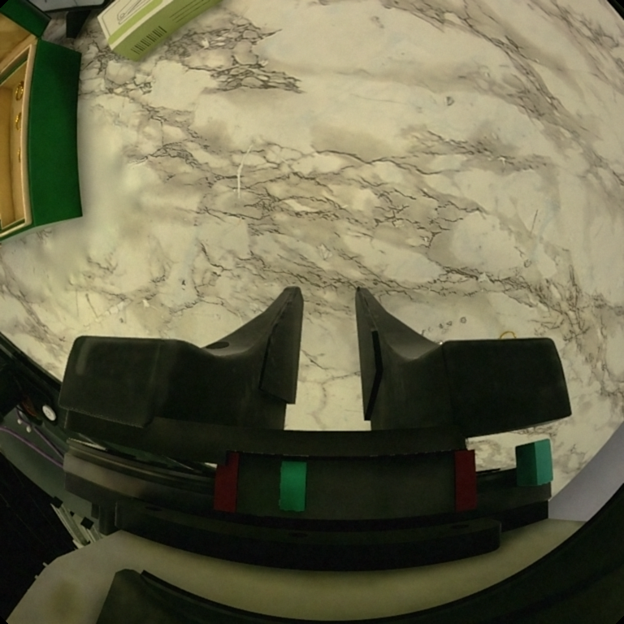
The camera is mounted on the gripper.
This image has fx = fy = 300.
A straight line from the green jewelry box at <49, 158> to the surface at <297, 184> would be 213 millimetres long.
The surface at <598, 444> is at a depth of 264 millimetres.
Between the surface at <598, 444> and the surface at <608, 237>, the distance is 312 millimetres.
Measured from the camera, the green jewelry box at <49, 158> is 155 millimetres away.
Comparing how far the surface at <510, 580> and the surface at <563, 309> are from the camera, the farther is the surface at <563, 309>.
